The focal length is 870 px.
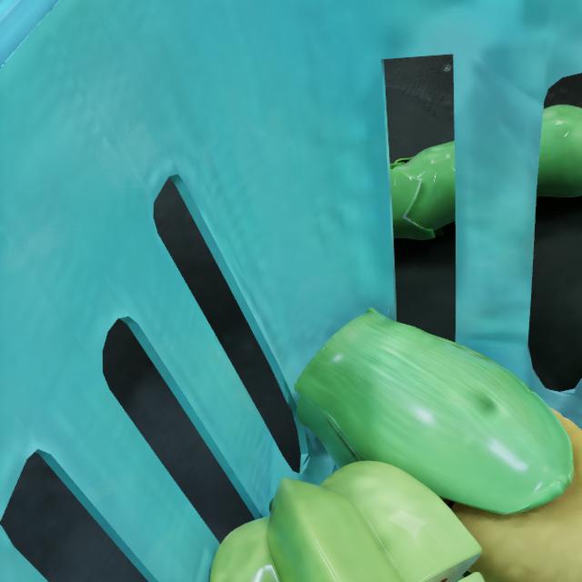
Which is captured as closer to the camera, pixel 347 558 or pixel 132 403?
pixel 347 558

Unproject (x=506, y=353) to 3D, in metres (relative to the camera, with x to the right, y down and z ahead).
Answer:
(0.052, 0.015, 0.210)

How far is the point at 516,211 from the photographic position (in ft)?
0.623

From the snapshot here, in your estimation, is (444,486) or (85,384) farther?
(444,486)

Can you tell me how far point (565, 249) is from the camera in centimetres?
25.8

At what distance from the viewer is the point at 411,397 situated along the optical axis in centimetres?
17.1

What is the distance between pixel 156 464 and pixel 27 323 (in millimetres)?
40

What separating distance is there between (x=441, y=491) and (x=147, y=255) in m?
0.070

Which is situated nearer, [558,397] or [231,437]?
[231,437]

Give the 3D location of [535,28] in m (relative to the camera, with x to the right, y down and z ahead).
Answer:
(0.047, -0.050, 0.167)

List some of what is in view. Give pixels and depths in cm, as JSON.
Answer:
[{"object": "green toy vegetable", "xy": [400, 416], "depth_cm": 17.0}]

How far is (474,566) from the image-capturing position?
17.1cm

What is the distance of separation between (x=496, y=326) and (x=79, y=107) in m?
0.114

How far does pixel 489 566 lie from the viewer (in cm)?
16.7

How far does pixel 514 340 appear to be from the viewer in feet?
0.682

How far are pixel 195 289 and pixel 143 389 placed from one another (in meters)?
0.040

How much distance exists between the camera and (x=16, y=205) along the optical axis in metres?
0.121

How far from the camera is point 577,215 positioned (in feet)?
0.880
